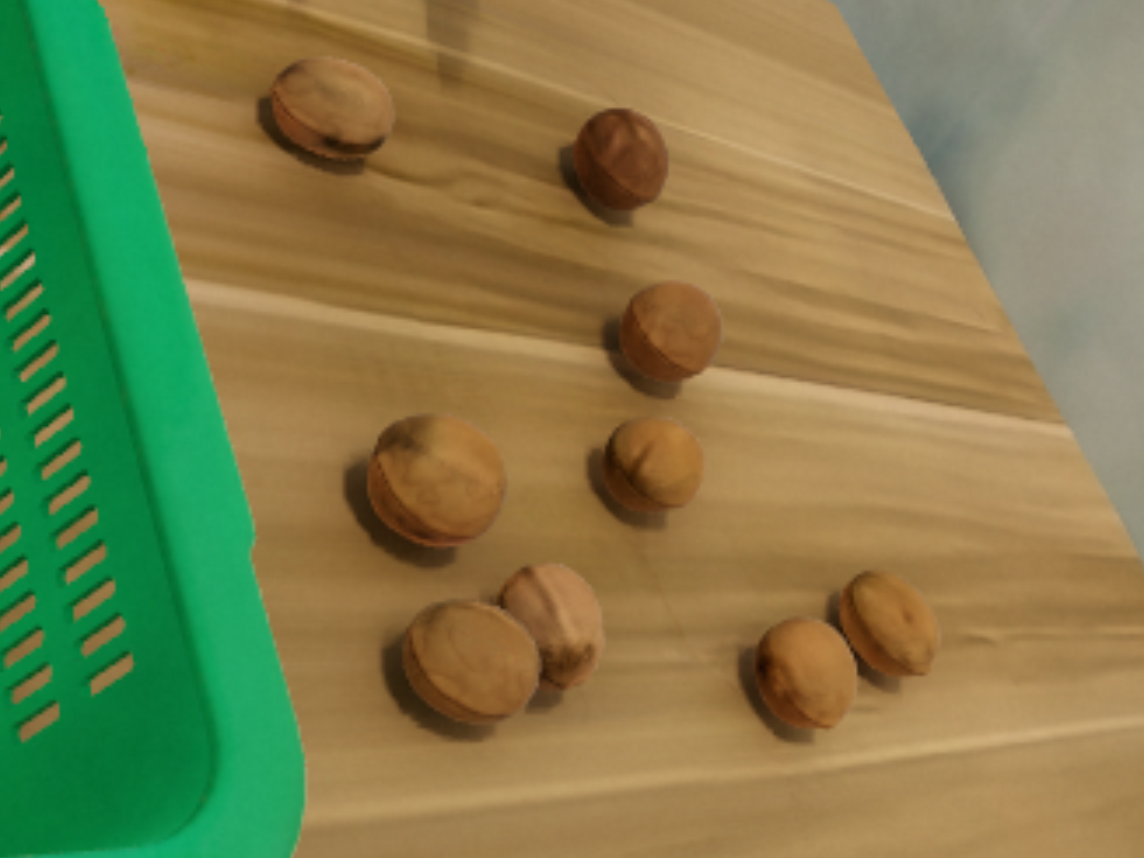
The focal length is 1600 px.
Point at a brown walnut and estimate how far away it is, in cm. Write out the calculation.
Position in the image: (872, 625)
Edge pixels: (847, 581), (930, 664)
Apparent span = √((930 - 847)² + (664 - 581)²) = 117 px
Real span ≈ 4.0 cm
Distance = focal length × real span / apparent span = 1600 × 4.0 / 117 = 54.7 cm
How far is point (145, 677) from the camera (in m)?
0.247
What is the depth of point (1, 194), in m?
0.292
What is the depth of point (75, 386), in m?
0.270
